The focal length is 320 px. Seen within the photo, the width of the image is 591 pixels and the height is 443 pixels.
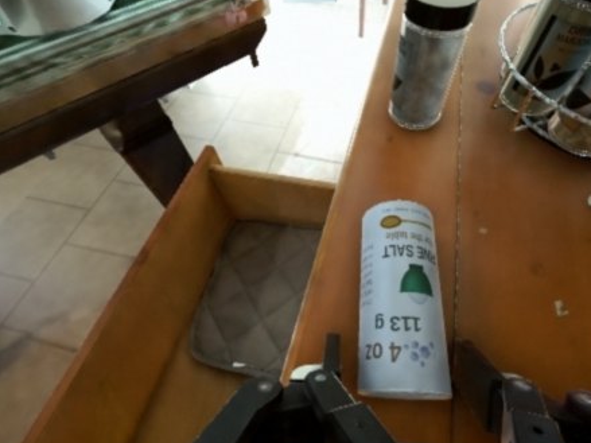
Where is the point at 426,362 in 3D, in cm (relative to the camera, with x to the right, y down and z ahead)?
(5.3, 5.7, 11.9)

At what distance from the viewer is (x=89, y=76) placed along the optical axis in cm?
50.0

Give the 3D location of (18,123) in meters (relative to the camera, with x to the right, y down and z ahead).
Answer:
(-0.363, -0.131, 0.490)

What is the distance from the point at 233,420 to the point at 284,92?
1.757 meters

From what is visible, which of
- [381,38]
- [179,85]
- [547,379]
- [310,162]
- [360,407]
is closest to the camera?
[360,407]

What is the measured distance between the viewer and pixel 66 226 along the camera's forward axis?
1.366m

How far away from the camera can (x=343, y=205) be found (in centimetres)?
21.3

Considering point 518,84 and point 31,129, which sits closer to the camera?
point 518,84

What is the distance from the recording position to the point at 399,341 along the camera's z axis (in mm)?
125

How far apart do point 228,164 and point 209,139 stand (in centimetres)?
19.6

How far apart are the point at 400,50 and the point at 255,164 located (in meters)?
1.256

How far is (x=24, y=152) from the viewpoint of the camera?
0.519 m

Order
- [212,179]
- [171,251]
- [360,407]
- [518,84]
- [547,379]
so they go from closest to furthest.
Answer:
[360,407] → [547,379] → [518,84] → [171,251] → [212,179]

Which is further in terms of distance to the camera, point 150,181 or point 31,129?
point 150,181

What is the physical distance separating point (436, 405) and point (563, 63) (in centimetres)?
22.1

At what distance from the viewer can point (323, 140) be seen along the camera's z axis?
1469 mm

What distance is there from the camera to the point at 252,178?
419 millimetres

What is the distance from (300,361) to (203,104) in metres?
1.725

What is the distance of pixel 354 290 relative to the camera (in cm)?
18.0

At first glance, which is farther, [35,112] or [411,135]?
[35,112]

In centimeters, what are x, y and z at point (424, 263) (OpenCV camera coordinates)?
(6.3, 2.0, 14.3)

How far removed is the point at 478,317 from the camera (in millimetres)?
162

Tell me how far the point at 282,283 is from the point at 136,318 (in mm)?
167
